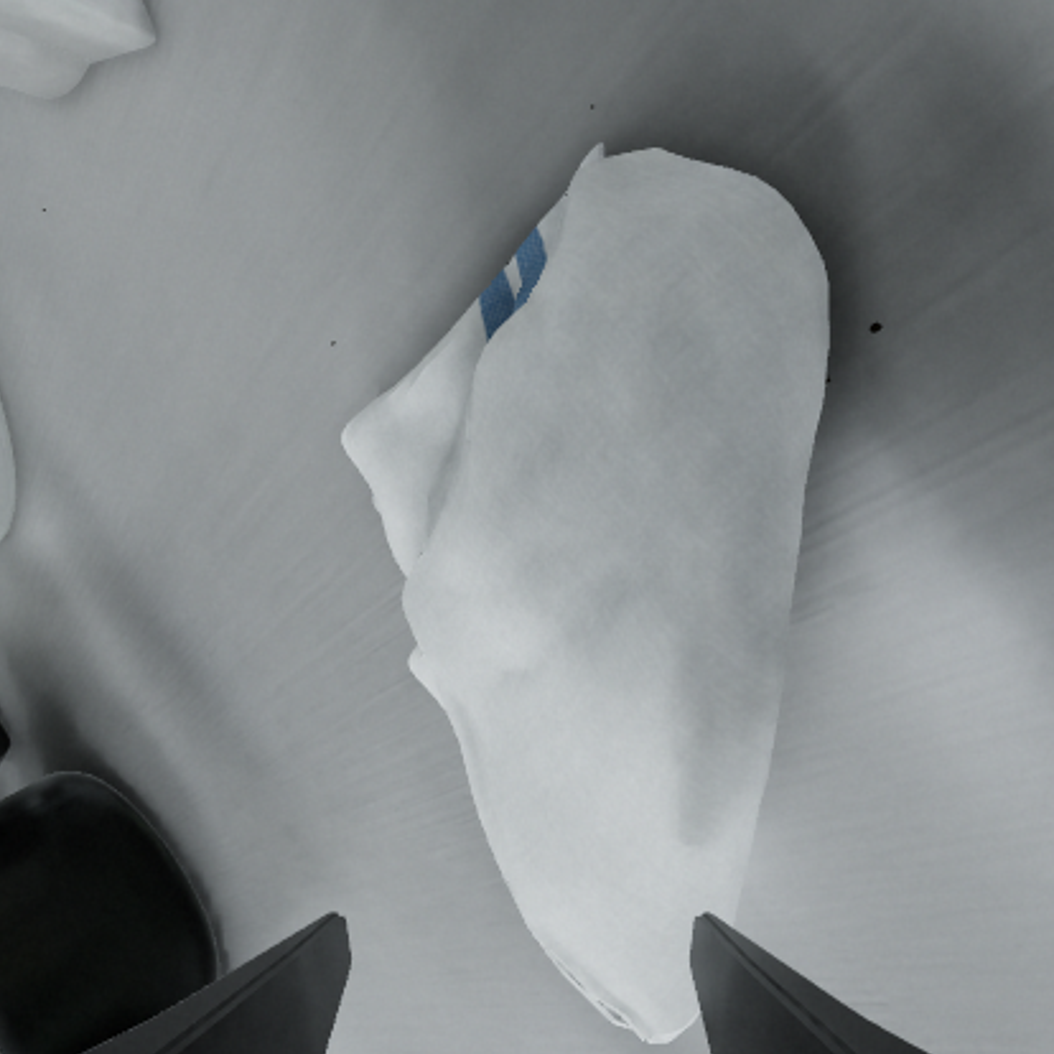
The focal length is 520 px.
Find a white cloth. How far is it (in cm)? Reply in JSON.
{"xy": [569, 393], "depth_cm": 9.6}
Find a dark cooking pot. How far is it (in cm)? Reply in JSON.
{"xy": [31, 935], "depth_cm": 31.6}
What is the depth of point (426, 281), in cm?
16.8
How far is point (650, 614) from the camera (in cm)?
9.8
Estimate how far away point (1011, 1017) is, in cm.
14.7
